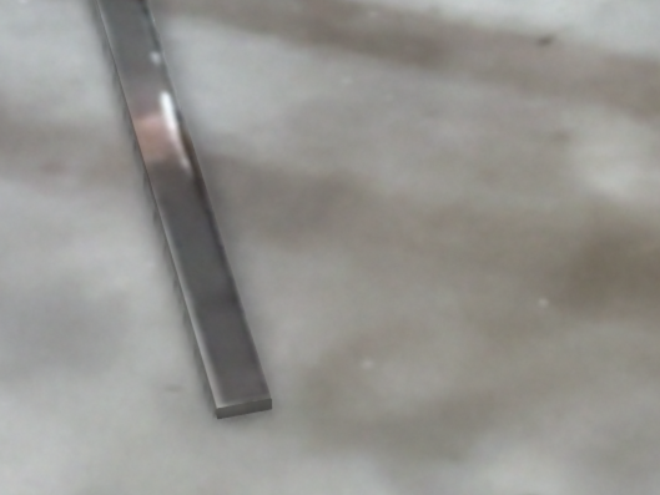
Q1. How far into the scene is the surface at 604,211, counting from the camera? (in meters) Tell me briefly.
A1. Around 1.25 metres.

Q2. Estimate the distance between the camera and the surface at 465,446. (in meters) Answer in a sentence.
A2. The surface at 465,446 sits about 1.18 metres away.

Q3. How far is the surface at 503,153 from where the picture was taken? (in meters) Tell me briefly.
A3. 1.27 metres, roughly.

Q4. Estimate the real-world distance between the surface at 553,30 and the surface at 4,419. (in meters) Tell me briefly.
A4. 0.24 metres or so.

